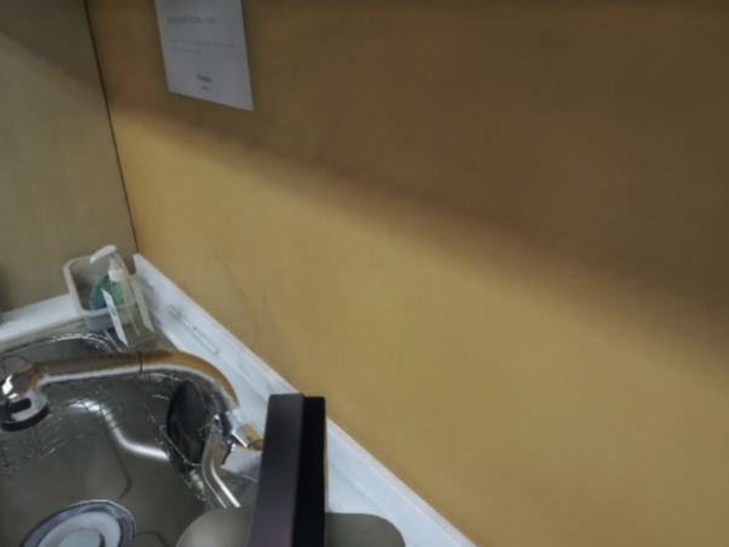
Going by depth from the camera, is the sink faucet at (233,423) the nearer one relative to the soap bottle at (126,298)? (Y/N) Y
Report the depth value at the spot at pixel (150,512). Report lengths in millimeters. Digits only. 1082
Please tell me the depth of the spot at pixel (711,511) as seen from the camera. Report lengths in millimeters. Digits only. 447
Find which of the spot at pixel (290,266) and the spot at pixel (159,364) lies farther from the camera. spot at pixel (290,266)
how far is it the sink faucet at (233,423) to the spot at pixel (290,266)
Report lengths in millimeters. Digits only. 229
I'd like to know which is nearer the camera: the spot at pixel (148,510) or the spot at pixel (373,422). spot at pixel (373,422)
